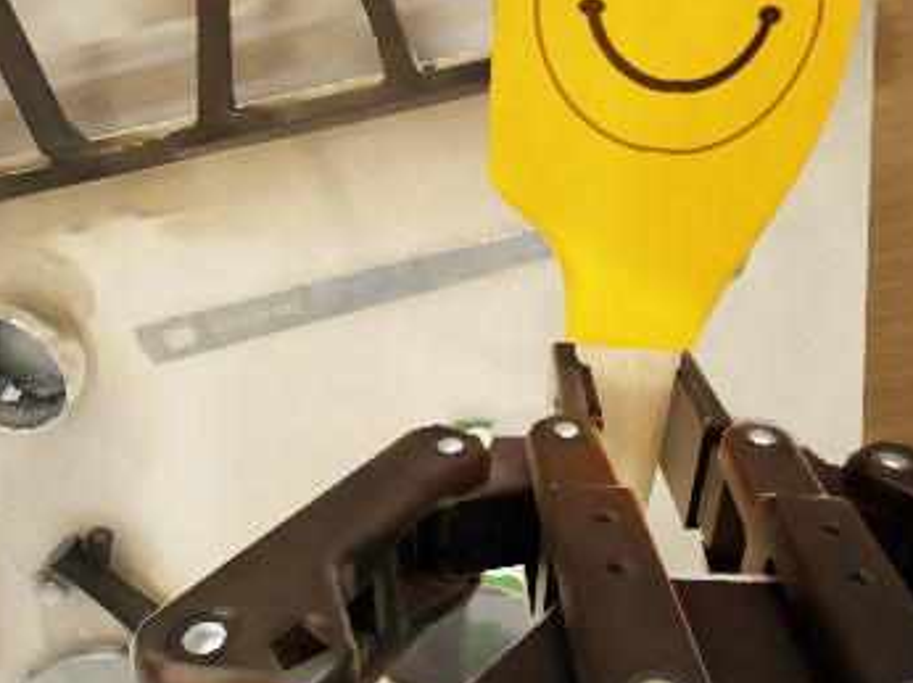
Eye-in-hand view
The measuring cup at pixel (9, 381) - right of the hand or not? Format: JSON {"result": false}
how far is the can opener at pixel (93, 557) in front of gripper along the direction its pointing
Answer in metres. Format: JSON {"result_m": 0.191}
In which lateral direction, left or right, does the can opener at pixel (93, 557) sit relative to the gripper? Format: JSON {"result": "left"}
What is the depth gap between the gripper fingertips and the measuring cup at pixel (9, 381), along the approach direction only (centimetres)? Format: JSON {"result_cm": 19.0}
